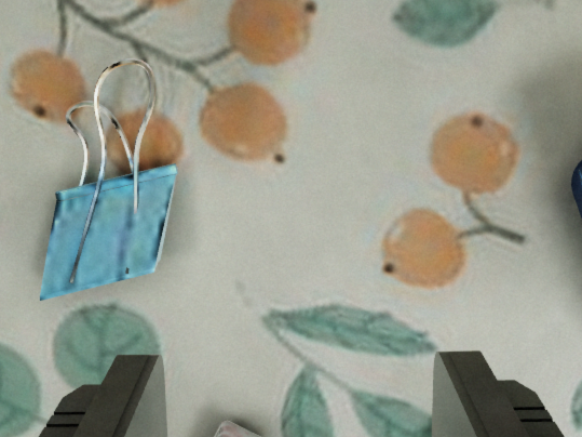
Q: By how much should the gripper move forward to bring its tips level with the blue binder clip located at (98, 235)?
A: Approx. 0.106 m.
Q: What's the move from fingertips to point (4, 212), per gripper axis?
A: I'd say 0.079 m left, 0.008 m up and 0.116 m forward.
Q: Should the end effector go left or right so it's aligned with the blue binder clip located at (98, 235)?
A: From what I can see, left.
